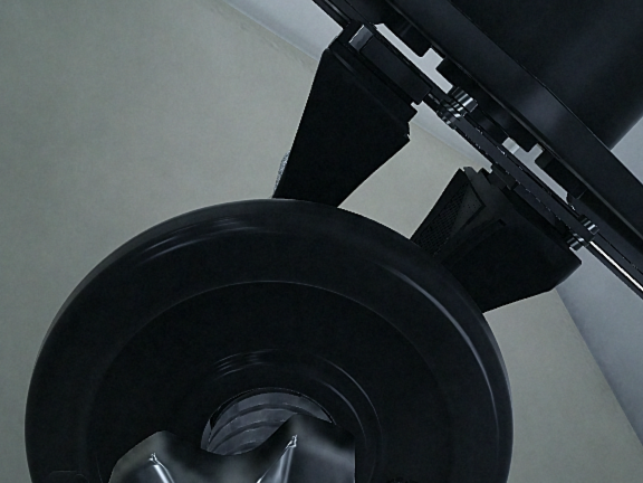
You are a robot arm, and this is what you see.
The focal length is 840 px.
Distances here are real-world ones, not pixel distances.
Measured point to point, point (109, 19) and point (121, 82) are 7.1 cm apart.
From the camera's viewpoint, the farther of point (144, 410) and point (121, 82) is point (121, 82).
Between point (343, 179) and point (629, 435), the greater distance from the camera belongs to point (629, 435).
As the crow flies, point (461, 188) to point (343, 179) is 4.6 cm.
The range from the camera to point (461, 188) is 21.8 cm.
